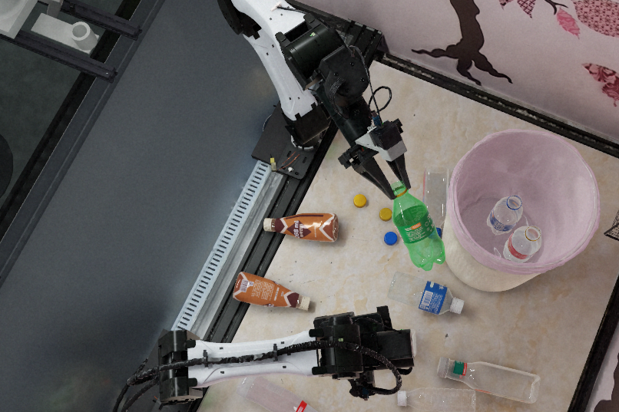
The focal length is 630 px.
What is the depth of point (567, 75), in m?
1.349
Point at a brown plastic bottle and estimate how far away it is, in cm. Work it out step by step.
Pixel: (266, 294)
Endpoints: (235, 284), (303, 301)
Size in the image = √((303 − 235)² + (301 − 284)²) = 70 px
Physical size ≈ 14.7 cm
Distance = focal length × physical size / size in the image = 630 × 14.7 / 70 = 132.3 cm
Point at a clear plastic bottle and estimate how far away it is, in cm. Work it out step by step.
Pixel: (437, 302)
Endpoints: (390, 283), (456, 305)
Size in the image = √((456 − 390)² + (305 − 283)²) = 70 px
Physical size ≈ 14.4 cm
Distance = focal length × physical size / size in the image = 630 × 14.4 / 70 = 129.6 cm
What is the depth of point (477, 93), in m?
1.517
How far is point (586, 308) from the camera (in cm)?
134.8
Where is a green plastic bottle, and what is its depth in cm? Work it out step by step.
Pixel: (409, 207)
Endpoints: (394, 182), (433, 263)
Size in the image = √((433 − 394)² + (263 − 182)²) = 90 px
Physical size ≈ 14.8 cm
Distance = focal length × physical size / size in the image = 630 × 14.8 / 90 = 103.6 cm
